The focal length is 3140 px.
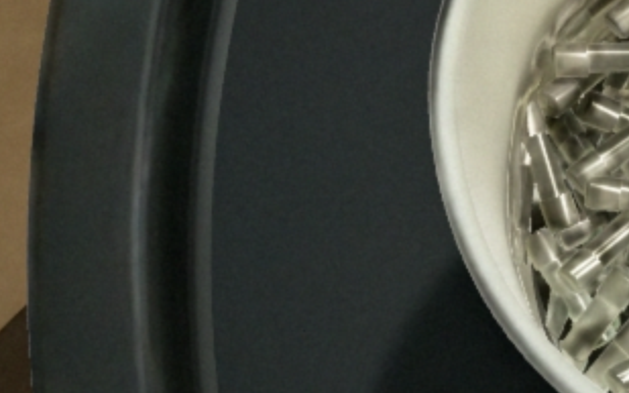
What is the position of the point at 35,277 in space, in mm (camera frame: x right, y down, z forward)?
(-44, 13, 495)

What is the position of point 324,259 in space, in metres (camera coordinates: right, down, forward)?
(0.002, 0.010, 0.503)

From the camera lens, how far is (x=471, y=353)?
49.7 cm

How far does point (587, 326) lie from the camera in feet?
1.516

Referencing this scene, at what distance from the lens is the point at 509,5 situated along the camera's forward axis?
1.446 ft

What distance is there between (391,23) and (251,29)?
23mm

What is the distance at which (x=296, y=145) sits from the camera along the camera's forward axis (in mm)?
508

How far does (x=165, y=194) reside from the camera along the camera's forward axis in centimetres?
50.1

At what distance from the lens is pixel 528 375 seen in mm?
495

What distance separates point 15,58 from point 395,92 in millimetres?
322

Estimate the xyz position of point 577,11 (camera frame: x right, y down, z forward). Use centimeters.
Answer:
(3.9, -2.8, 47.1)

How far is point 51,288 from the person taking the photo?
494 mm

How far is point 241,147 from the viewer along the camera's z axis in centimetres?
50.9

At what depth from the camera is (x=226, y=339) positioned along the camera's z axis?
0.501 metres
